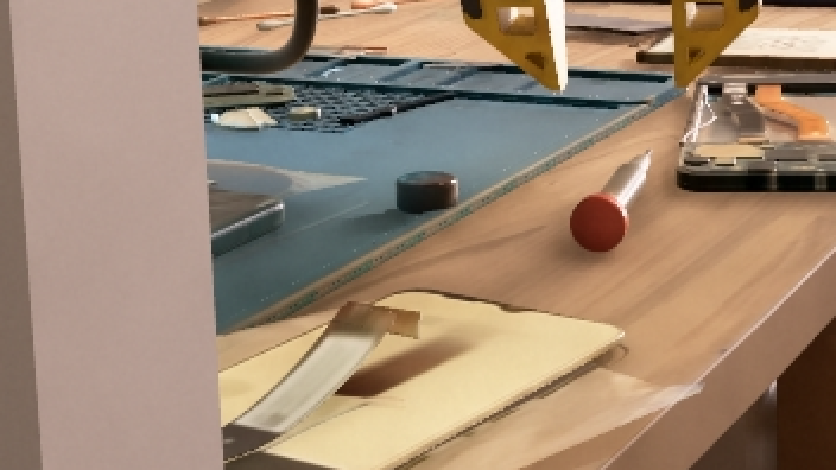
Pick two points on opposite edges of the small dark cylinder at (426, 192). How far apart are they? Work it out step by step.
Physical span ≈ 1.9 cm
Opposite edges: (397, 192), (458, 192)
Span in pixels = 458 - 397 = 61 px
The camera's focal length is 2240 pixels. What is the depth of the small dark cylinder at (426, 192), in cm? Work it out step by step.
Distance from the camera = focal length * physical span / span in pixels = 2240 * 1.9 / 61 = 69.8 cm
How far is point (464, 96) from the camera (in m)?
0.841
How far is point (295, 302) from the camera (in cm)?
59.6
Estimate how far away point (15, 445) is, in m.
0.301
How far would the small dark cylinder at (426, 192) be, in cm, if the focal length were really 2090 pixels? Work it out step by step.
Distance from the camera = focal length * physical span / span in pixels = 2090 * 1.9 / 61 = 65.1 cm
